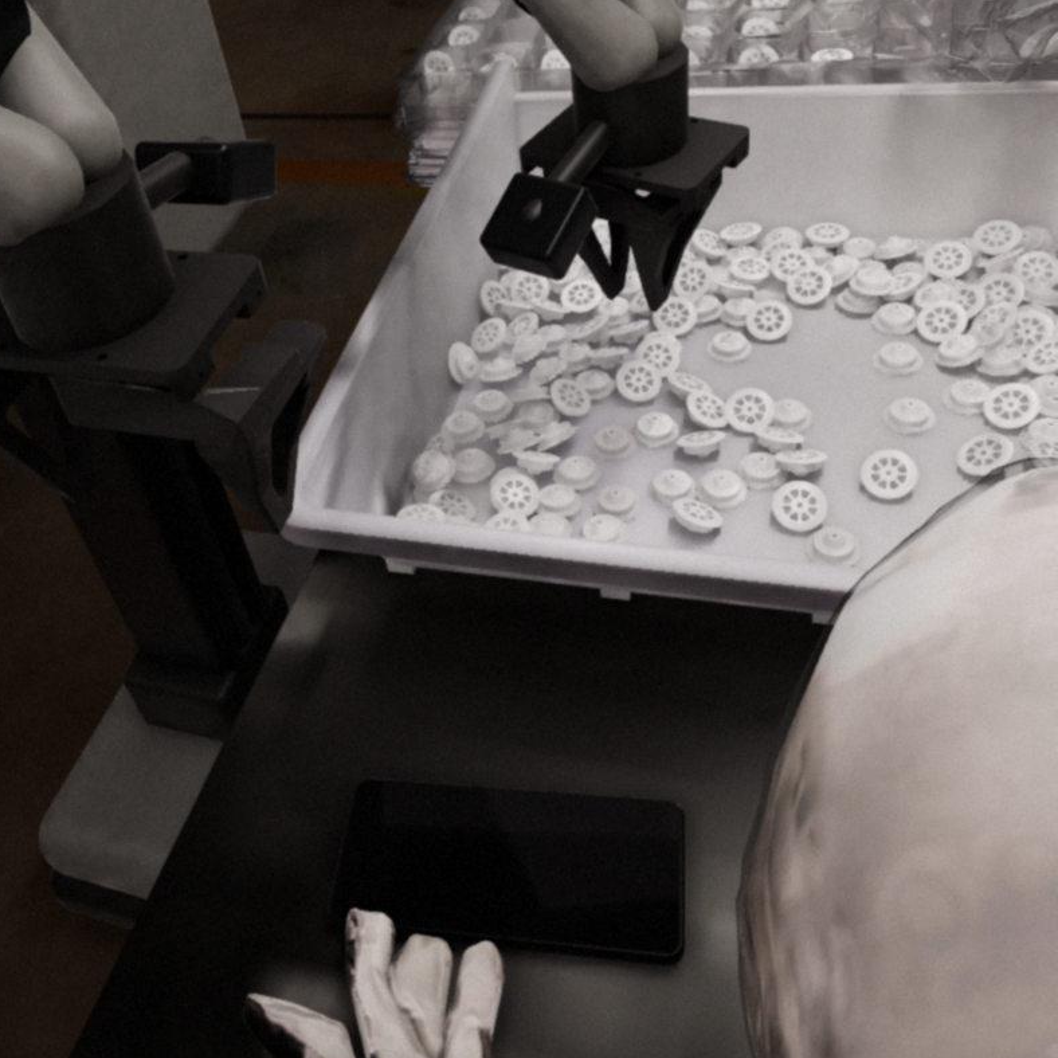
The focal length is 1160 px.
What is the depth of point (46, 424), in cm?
100.3
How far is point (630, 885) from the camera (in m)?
0.51
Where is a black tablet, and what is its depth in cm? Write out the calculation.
Location: (410, 853)
Edge pixels: (341, 847), (684, 884)
Size in the image = sqrt((684 - 341)**2 + (884 - 847)**2) = 345 px
Real size ~ 15.5 cm
Depth = focal length * real size / size in the image = 1160 * 15.5 / 345 = 52.1 cm
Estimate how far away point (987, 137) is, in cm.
77.3
